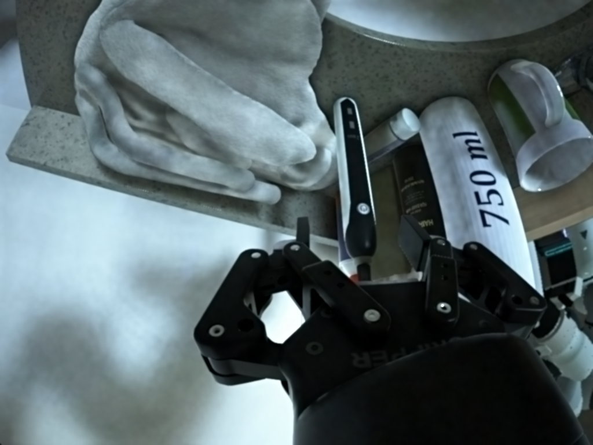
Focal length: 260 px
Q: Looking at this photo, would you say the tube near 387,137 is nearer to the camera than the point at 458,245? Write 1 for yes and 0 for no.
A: 0
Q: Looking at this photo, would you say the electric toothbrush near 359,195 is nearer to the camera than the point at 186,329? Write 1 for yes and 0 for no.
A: 1
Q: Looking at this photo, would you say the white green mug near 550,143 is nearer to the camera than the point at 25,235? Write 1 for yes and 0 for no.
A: 1
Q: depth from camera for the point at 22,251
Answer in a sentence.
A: The distance between the lens and the point at 22,251 is 16.5 centimetres.
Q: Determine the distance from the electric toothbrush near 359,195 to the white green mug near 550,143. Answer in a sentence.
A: In the real scene, the electric toothbrush near 359,195 and the white green mug near 550,143 are separated by 16.4 centimetres, point to point.
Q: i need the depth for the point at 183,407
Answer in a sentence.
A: From the viewpoint of this photo, the point at 183,407 is 22.1 centimetres away.
